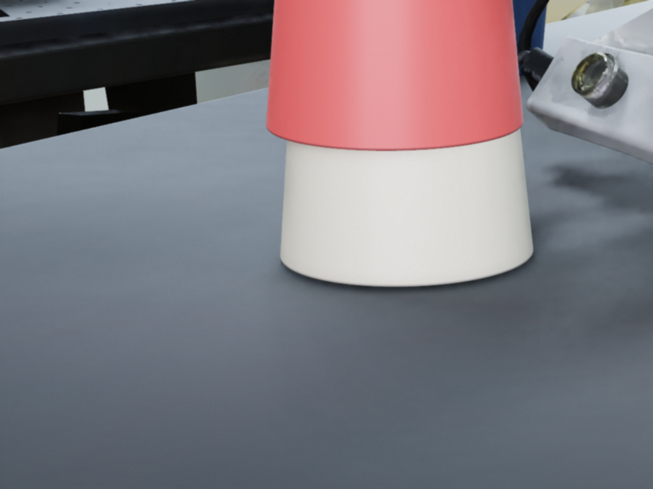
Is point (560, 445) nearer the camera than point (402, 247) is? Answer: yes
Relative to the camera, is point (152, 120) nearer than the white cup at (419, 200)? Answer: no
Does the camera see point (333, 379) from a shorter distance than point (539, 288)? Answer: yes
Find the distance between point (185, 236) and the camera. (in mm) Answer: Roughly 587 millimeters.
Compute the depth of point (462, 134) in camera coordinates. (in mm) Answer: About 501 millimeters.
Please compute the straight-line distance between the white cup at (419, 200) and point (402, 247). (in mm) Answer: 16 millimeters
